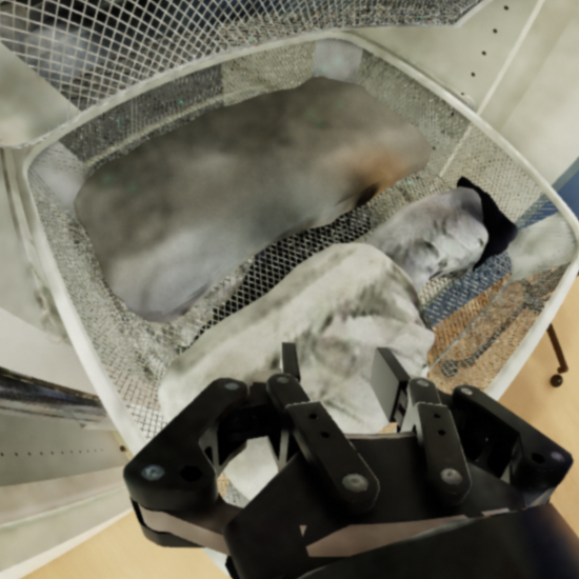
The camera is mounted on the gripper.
Say which is more distant from the camera: point <520, 56> or the white closet panel at <23, 554>. Answer in a sentence.
Answer: Of point <520, 56> and the white closet panel at <23, 554>, the one sitting further away is point <520, 56>.
Note to self: check how much farther the grey socks at <453, 223> is from the camera than point <352, 466>. Answer in a sentence.
Answer: Behind point <352, 466>, at a greater camera distance, sits the grey socks at <453, 223>, by 21.4 cm.
Say the depth of the dark washing at <278, 190>. Answer in a sentence.
Answer: In camera coordinates, the dark washing at <278, 190> has a depth of 28.7 cm.
What's farther from the viewpoint: the wire basket drawer at <542, 254> or point <496, 390>? Answer in a sentence.
Answer: When the wire basket drawer at <542, 254> and point <496, 390> are compared by camera distance, the farther is the wire basket drawer at <542, 254>.
How far off is the grey socks at <453, 223> from the wire basket drawer at <542, 254>? Answer in a sentence.
Answer: Taking depth into account, the wire basket drawer at <542, 254> and the grey socks at <453, 223> are 13.5 cm apart.
i need the depth for point <375, 316>
Tell me briefly.
Answer: Point <375, 316> has a depth from the camera of 22.4 cm.
Point <20, 307> is how far from the camera? Answer in a sentence.
Answer: Relative to the camera, point <20, 307> sits at a depth of 14.0 cm.
